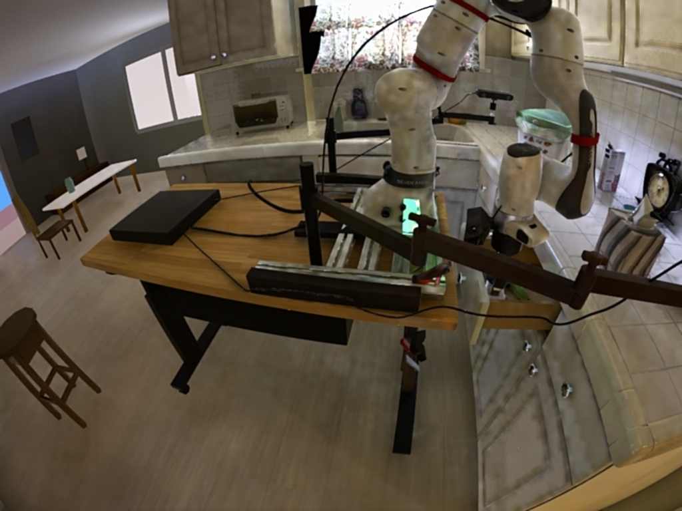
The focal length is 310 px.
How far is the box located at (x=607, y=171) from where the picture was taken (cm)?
approx. 86 centimeters
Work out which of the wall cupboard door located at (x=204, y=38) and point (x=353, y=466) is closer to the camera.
point (x=353, y=466)
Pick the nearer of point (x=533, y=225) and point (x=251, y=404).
point (x=533, y=225)
